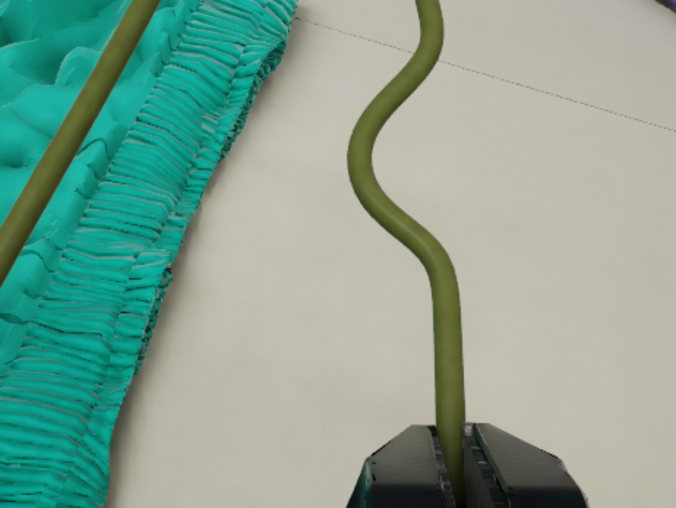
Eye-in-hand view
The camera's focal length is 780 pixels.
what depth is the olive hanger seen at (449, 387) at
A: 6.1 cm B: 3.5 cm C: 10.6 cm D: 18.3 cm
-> C
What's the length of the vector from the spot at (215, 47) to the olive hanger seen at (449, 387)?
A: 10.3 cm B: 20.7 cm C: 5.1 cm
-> B
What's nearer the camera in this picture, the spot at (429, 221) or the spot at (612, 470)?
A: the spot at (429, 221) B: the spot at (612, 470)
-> B
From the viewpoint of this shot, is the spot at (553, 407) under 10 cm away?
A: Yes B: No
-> B
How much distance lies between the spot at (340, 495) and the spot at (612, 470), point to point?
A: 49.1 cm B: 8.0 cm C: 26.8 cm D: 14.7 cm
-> B
